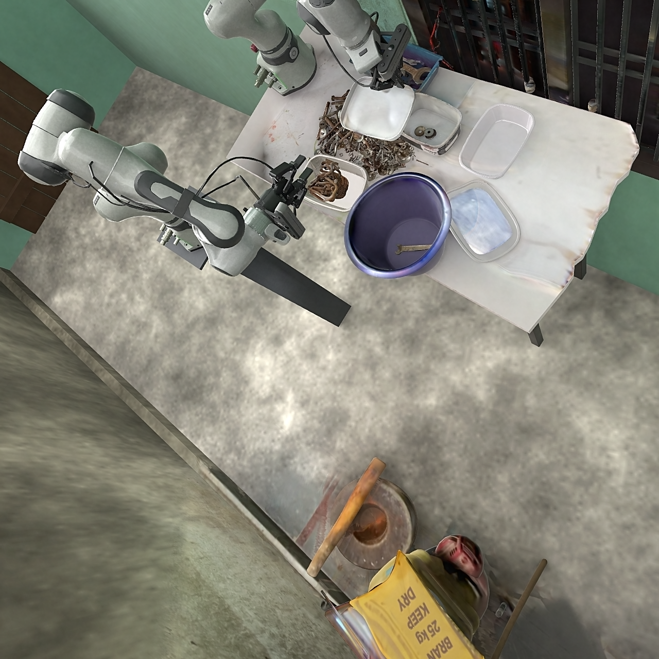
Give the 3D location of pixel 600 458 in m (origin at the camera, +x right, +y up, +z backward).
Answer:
(1.127, -0.539, -2.352)

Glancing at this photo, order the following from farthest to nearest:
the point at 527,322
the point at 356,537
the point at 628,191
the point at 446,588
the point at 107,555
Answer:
the point at 356,537, the point at 446,588, the point at 107,555, the point at 628,191, the point at 527,322

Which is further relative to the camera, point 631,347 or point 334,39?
point 631,347

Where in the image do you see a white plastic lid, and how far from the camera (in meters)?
(369, 105), 1.539 meters

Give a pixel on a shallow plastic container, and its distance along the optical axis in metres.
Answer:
(482, 217), 1.535 metres

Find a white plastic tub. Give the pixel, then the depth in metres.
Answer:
(449, 123), 1.636 metres

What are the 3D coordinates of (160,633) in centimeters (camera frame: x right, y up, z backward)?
(-52.0, -93.4, -173.6)

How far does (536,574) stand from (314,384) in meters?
1.35

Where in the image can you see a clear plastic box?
[492, 160]

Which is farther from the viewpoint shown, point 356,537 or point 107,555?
point 356,537

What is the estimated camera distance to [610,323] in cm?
246.4

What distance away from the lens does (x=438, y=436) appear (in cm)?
265.0

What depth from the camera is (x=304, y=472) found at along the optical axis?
2.88m

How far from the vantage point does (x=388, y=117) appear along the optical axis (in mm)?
1507

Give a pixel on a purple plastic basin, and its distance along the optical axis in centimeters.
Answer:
(414,209), 158.8 centimeters

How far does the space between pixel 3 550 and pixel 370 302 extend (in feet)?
6.30

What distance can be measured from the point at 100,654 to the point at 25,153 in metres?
1.30

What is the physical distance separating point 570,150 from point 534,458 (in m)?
1.45

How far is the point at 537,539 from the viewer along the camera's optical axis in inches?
93.51

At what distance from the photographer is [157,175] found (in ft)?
4.06

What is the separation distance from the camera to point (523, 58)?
148.3cm

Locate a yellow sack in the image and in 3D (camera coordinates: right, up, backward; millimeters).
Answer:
[411,627], at (243, -888, -1683)

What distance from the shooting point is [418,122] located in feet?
5.49
